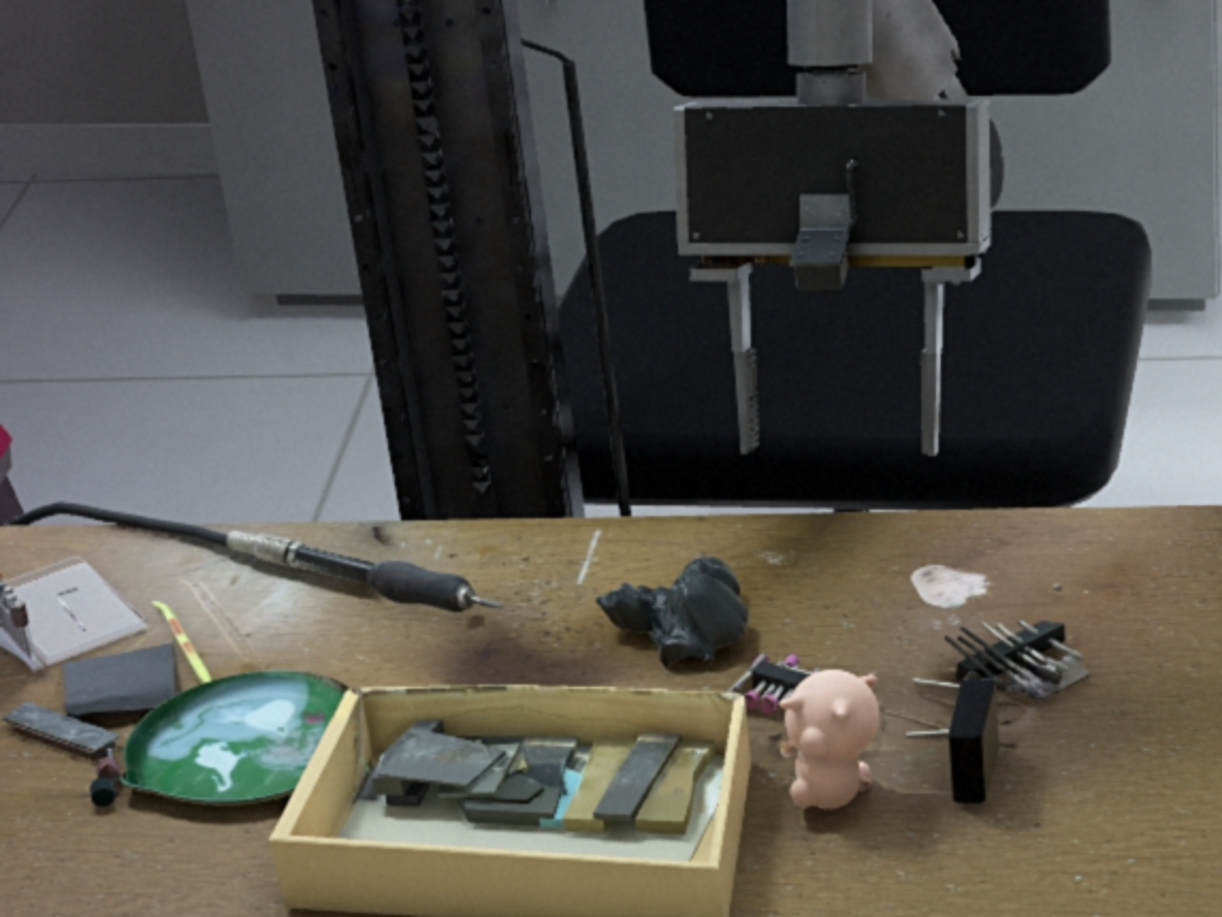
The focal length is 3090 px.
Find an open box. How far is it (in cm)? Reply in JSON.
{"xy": [636, 903], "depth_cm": 150.6}
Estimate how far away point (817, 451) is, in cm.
253.7
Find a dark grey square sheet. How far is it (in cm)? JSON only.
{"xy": [111, 681], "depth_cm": 173.7}
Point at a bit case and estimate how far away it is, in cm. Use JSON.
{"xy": [20, 632], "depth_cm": 176.3}
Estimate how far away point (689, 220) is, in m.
1.626
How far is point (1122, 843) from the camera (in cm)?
154.5
